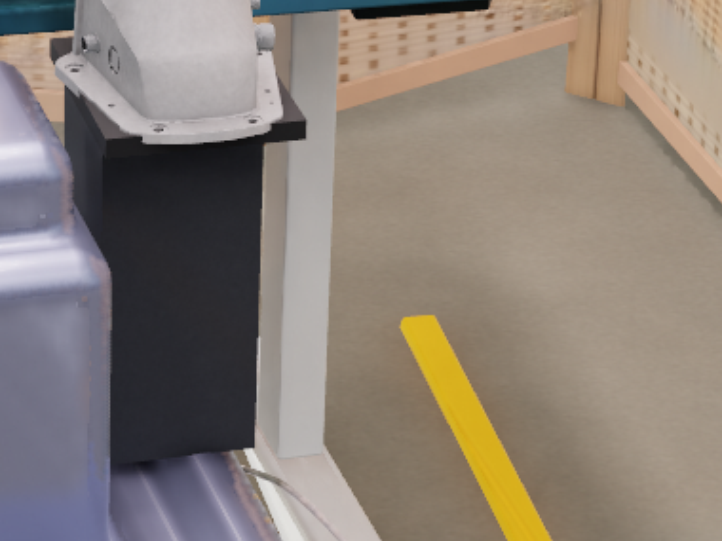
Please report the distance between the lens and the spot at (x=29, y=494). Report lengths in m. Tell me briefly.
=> The depth at the spot at (x=29, y=494) is 3.44 metres.
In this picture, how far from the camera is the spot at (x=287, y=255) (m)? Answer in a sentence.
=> By my estimate, the spot at (x=287, y=255) is 4.28 metres from the camera.
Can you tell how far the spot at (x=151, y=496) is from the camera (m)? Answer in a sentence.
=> In this image, the depth of the spot at (x=151, y=496) is roughly 3.65 metres.
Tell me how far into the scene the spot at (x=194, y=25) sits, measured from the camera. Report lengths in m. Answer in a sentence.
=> The distance between the lens and the spot at (x=194, y=25) is 3.45 metres.
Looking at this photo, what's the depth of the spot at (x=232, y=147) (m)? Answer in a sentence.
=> Along the camera's viewing axis, the spot at (x=232, y=147) is 3.55 metres out.
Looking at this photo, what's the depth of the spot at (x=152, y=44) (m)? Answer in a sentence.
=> The spot at (x=152, y=44) has a depth from the camera of 3.44 metres.
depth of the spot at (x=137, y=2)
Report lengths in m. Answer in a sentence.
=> The camera sees the spot at (x=137, y=2) at a depth of 3.46 metres.
